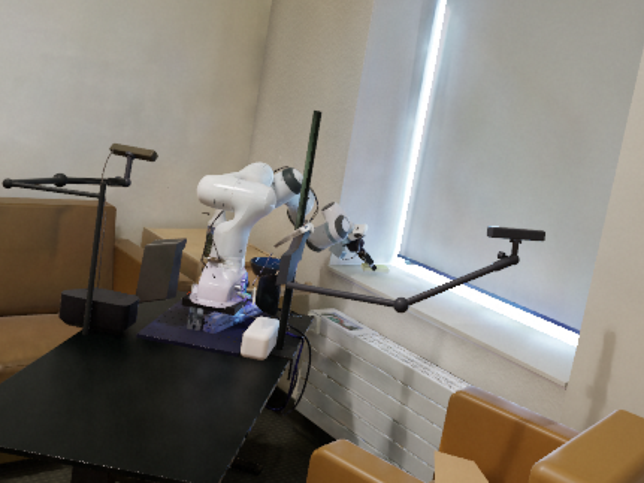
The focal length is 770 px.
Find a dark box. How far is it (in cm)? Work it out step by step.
Pixel: (124, 313)
Endpoints: (91, 308), (137, 316)
Apparent span = √((137 - 91)² + (316 - 308)²) = 47 px
Physical span ≈ 13.0 cm
Depth = focal length · physical span / apparent span = 770 · 13.0 / 47 = 213.0 cm
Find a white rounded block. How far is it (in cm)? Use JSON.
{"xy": [256, 341], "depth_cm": 226.2}
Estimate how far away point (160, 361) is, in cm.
214.8
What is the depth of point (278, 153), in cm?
367.6
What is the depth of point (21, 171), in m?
3.176
